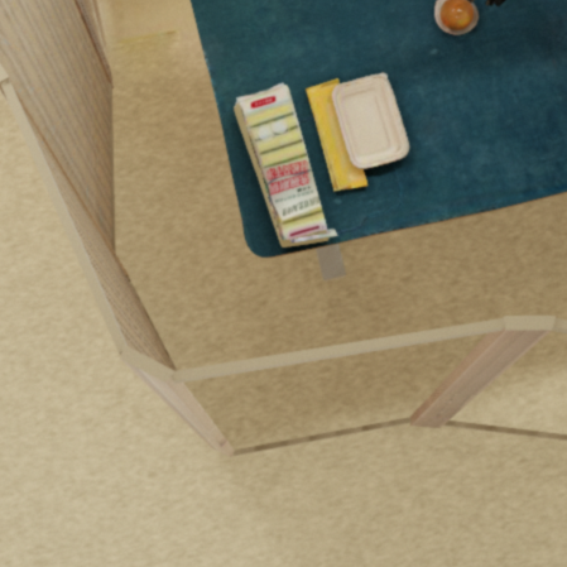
Input: Say the depth of the spot at (272, 38).
Output: 316cm
Input: Report the point-to-point distance between the yellow package near (340, 159) and the spot at (368, 24).
Output: 30cm
Input: Any idea how far the spot at (481, 104) is from the spot at (272, 38)?
Output: 46cm
Input: How far from the camera would you say the yellow package near (340, 159) is?
Output: 310cm
Input: Report the depth value at the spot at (488, 169).
Output: 311cm
Input: How far do you reckon the spot at (270, 76) is from the spot at (424, 212)?
Output: 43cm
